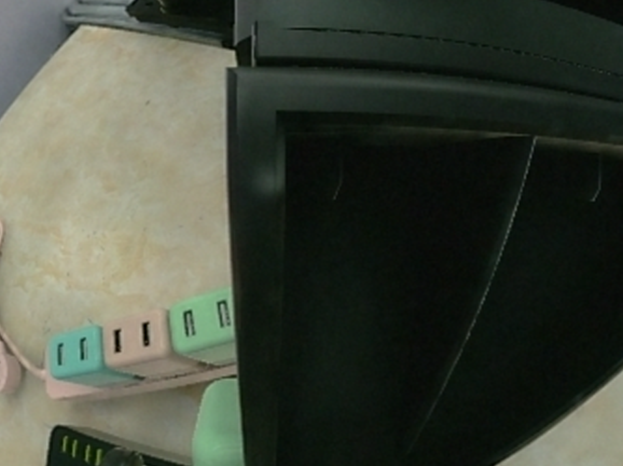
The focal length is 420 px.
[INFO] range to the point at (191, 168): 32.3cm
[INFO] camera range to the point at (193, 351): 18.1cm
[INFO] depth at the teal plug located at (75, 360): 18.9cm
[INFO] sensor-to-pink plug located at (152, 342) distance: 18.4cm
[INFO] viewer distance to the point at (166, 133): 34.8cm
